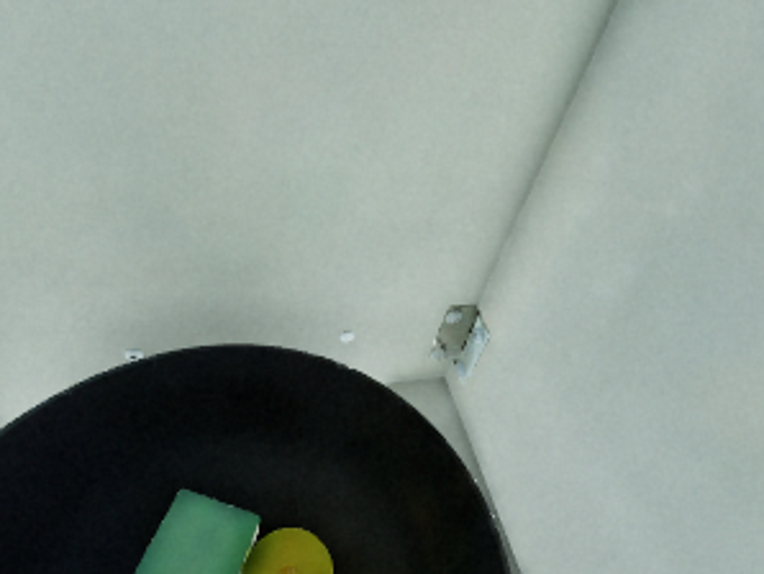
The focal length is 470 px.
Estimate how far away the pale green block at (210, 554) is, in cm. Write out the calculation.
Real size ~ 3.4 cm
Edge pixels: (156, 532), (243, 567)
Apparent size = sqrt((243 - 156)**2 + (567 - 532)**2) = 94 px
Distance from the camera = focal length * real size / apparent size = 470 * 3.4 / 94 = 17.0 cm
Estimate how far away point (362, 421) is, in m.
0.194
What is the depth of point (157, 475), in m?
0.199
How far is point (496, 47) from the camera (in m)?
0.145
